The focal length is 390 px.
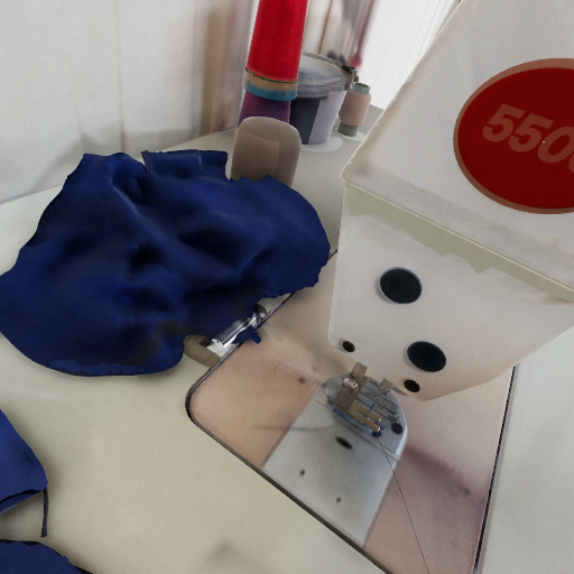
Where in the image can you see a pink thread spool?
(359, 107)

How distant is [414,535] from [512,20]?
0.224m

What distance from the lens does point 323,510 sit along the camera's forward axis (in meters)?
0.203

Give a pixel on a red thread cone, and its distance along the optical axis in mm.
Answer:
(275, 39), 408 mm

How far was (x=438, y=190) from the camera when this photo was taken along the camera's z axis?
12.1 cm

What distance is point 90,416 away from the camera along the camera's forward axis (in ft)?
0.697

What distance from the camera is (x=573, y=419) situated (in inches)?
11.09

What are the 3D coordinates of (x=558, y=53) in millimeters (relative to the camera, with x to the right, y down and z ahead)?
(66, -57, 95)

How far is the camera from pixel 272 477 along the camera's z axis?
211mm

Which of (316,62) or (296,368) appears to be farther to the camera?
(316,62)

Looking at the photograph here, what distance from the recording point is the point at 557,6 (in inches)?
3.63

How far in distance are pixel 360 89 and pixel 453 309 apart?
50.7 cm

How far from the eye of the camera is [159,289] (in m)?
0.252

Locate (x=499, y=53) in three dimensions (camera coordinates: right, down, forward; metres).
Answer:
(0.055, -0.061, 0.101)

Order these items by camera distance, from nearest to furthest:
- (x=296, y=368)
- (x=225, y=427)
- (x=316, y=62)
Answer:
(x=225, y=427)
(x=296, y=368)
(x=316, y=62)

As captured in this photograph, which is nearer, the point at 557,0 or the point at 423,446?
the point at 557,0

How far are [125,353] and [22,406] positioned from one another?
5.7cm

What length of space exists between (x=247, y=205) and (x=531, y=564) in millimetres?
290

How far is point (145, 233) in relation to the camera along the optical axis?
259 millimetres
